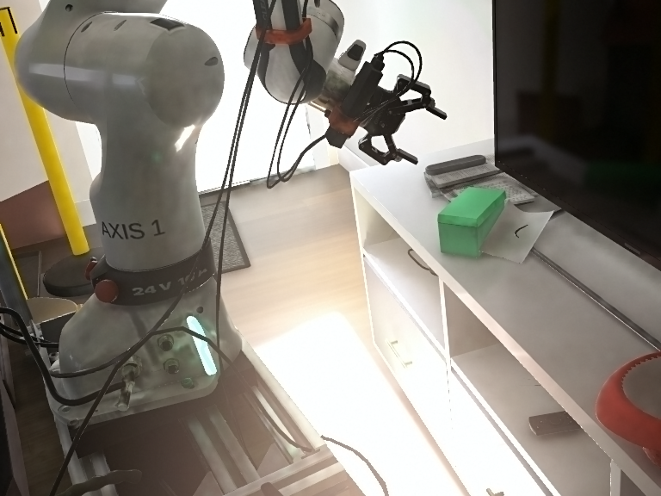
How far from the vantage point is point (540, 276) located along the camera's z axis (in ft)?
4.201

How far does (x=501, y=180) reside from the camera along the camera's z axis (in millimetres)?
1620

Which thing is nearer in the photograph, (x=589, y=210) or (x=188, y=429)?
(x=188, y=429)

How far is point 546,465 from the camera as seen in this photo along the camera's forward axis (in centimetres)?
116.4

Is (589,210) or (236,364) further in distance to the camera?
(589,210)

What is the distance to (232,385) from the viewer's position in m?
0.838

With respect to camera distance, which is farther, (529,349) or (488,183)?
(488,183)

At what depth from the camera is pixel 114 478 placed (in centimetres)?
73.7

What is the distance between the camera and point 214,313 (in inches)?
32.81

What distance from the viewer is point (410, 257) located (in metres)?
1.854

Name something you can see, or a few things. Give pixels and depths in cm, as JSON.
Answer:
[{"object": "curled white paper", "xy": [510, 219], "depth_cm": 144.8}, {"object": "green box", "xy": [466, 230], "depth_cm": 135.5}]

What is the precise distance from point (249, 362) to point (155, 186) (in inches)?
9.20

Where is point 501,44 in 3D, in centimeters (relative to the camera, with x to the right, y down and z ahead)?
(33.8, -40.3, 149.9)

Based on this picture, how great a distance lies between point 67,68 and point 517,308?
783 mm

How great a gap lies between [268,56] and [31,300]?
530 mm

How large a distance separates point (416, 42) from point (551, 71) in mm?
1179

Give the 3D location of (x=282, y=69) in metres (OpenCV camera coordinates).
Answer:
(-0.068, -0.253, 1.074)

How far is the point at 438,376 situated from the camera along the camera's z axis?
1.556 meters
